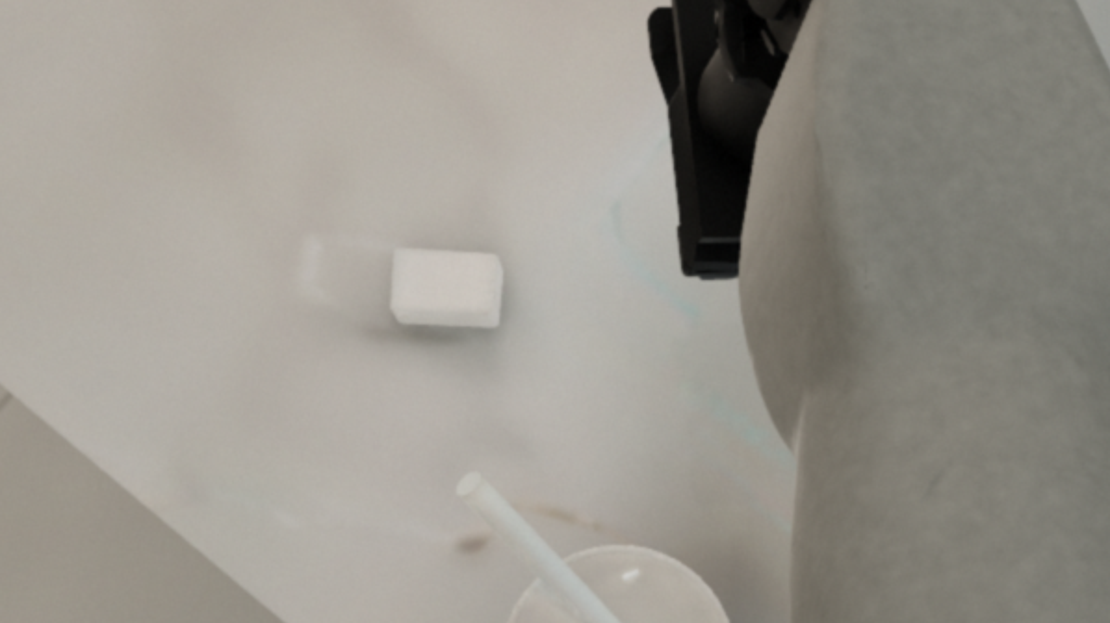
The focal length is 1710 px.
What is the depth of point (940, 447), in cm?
39.9
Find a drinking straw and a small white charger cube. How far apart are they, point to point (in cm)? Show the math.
Drinking straw: pixel (598, 620), depth ≈ 68.2 cm
Small white charger cube: pixel (422, 282), depth ≈ 85.9 cm
Offset across the image ≈ 17.4 cm
Depth offset = 85.9 − 68.2 = 17.7 cm
Straight-line distance = √(offset across the image² + depth offset²) = √(17.4² + 17.7²) = 24.8 cm
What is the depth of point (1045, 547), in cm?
38.0
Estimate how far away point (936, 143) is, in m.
0.436
